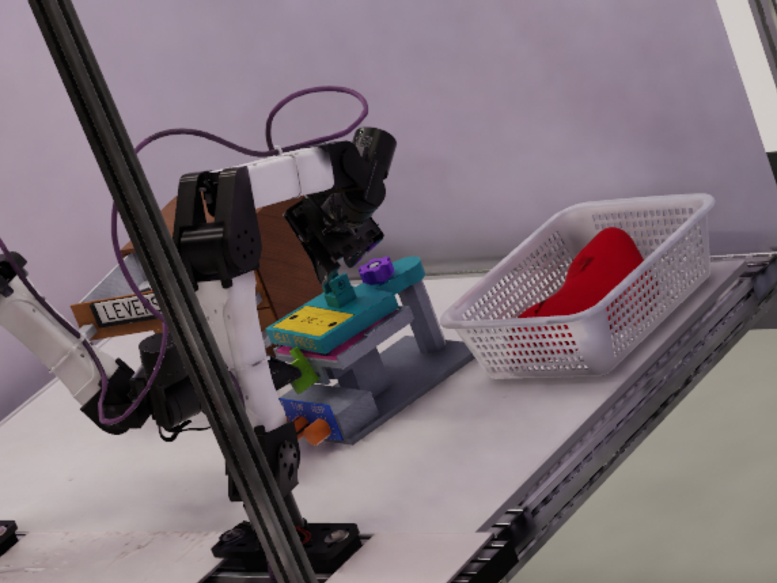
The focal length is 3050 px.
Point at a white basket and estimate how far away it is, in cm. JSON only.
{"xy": [601, 347], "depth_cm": 389.0}
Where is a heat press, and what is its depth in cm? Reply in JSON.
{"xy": [393, 382], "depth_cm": 412.8}
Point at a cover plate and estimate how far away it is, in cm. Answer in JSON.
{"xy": [314, 321], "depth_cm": 407.1}
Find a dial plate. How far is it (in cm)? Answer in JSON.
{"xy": [317, 413], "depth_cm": 402.7}
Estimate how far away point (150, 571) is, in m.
3.871
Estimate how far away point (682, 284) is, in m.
4.026
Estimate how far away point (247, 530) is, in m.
3.815
